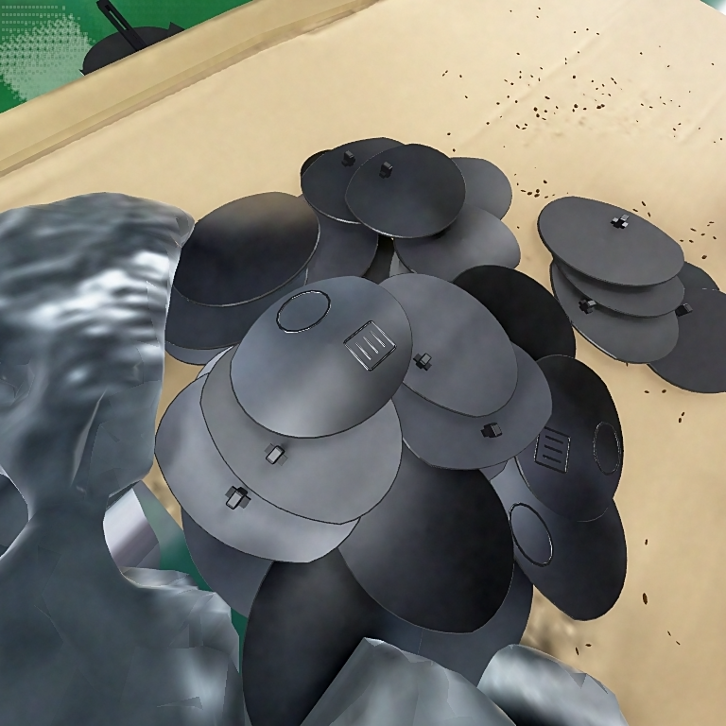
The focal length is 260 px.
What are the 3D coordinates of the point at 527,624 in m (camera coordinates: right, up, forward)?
(0.063, -0.100, 0.099)

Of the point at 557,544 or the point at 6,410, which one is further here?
the point at 557,544

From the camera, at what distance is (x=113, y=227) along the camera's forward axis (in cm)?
8.4

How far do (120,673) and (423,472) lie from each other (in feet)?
0.263

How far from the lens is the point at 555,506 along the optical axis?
10.1cm

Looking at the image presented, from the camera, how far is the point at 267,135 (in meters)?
0.146

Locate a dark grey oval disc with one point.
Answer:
(639, 263)

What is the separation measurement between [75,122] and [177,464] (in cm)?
17.4

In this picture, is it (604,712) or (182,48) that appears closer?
(604,712)

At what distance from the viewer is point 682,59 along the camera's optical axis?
0.208 m

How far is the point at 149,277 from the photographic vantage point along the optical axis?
0.078 m

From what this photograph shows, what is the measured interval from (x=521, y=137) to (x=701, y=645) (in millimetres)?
271

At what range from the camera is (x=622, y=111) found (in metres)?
0.186

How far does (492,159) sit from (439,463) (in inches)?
7.48

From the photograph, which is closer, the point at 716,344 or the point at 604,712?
the point at 604,712

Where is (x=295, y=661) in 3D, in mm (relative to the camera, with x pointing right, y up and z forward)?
(-20, -90, 78)

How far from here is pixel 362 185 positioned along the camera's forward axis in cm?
12.8

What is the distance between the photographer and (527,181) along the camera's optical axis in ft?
0.531
